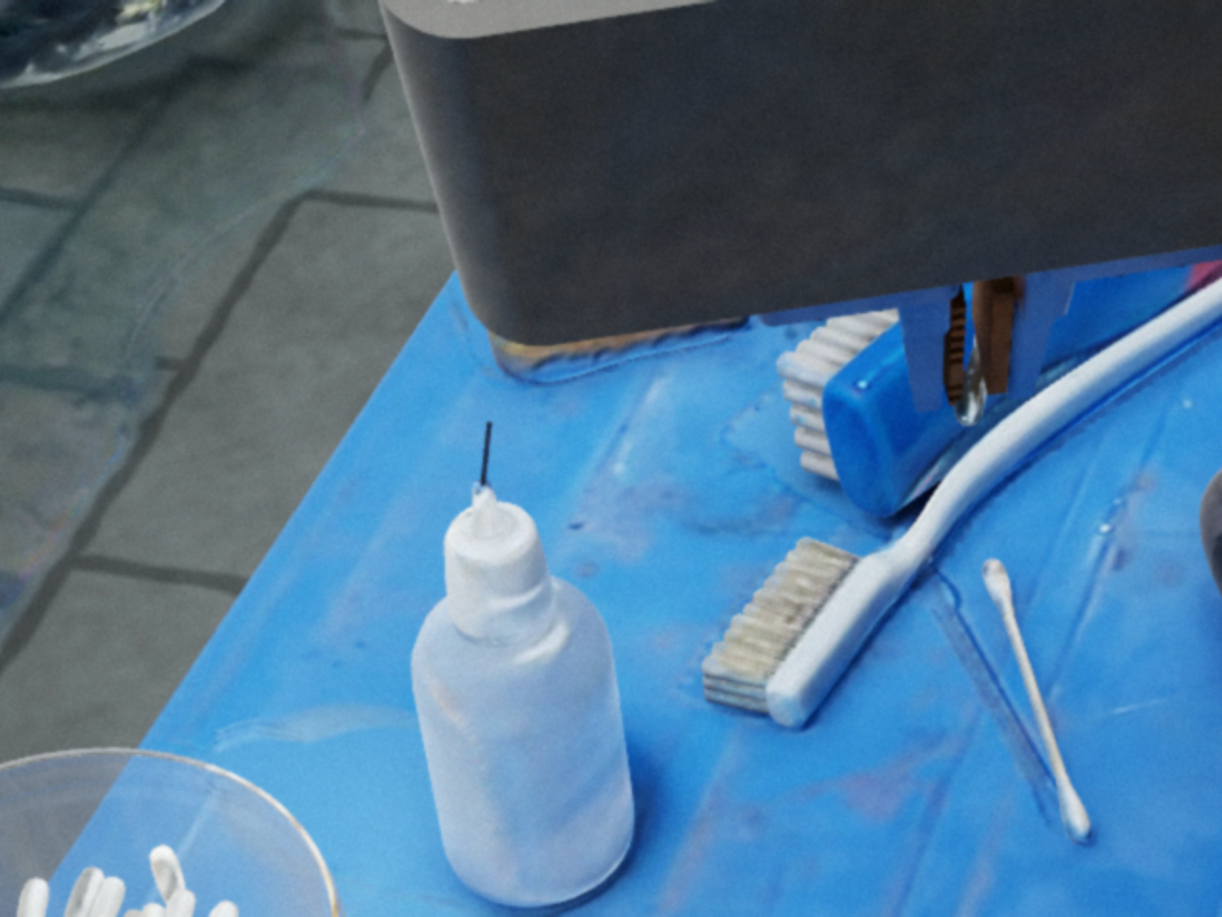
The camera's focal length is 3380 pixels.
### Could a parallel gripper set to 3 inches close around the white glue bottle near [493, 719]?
yes

